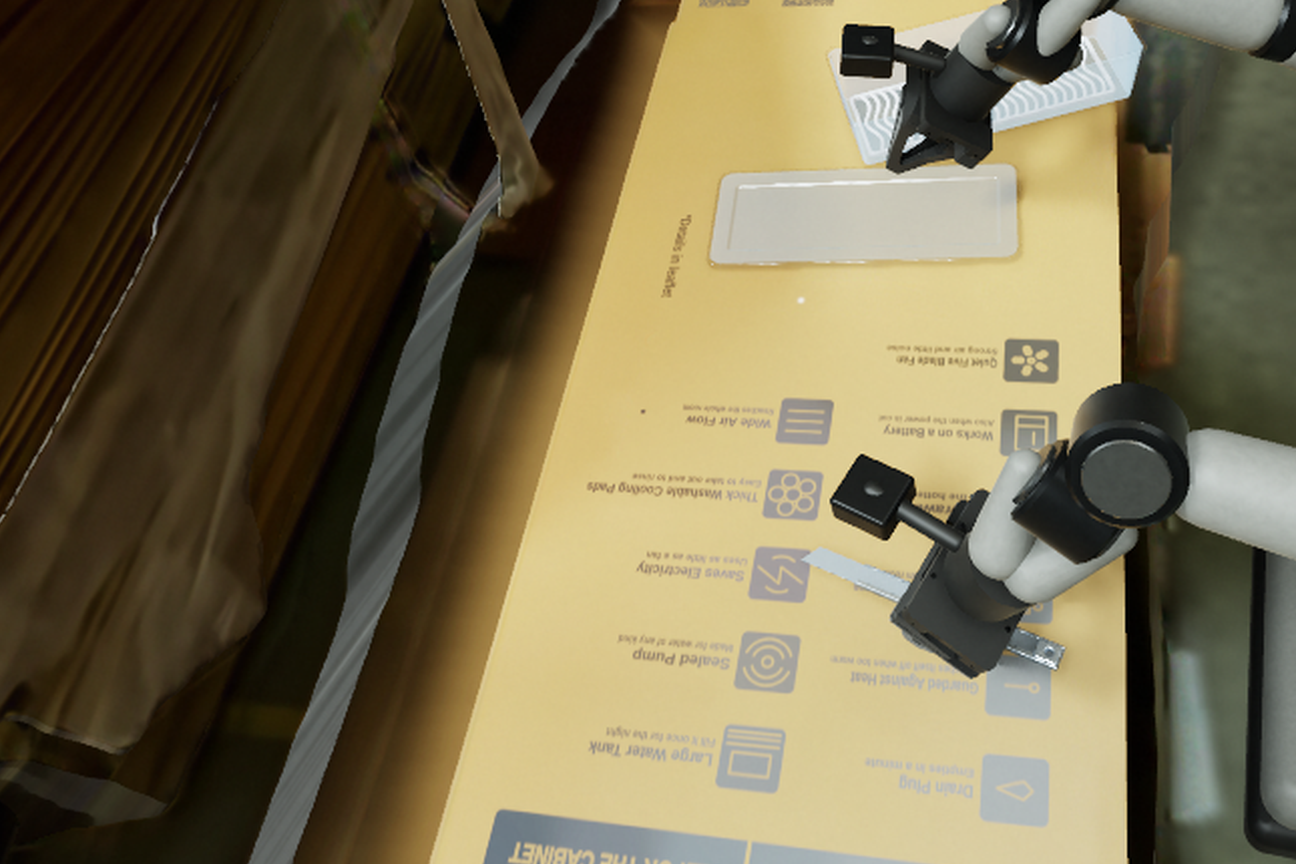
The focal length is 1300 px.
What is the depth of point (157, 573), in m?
1.63
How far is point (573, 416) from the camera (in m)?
1.13
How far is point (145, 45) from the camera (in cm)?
170.3
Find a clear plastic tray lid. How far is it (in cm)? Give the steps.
Position in the image: (746, 222)
Edges: (711, 219), (1020, 212)
Span in the image = √((1020 - 711)² + (219 - 212)²) = 309 px
Physical span ≈ 28.9 cm
Depth = focal length × physical span / span in the image = 1300 × 28.9 / 309 = 121.6 cm
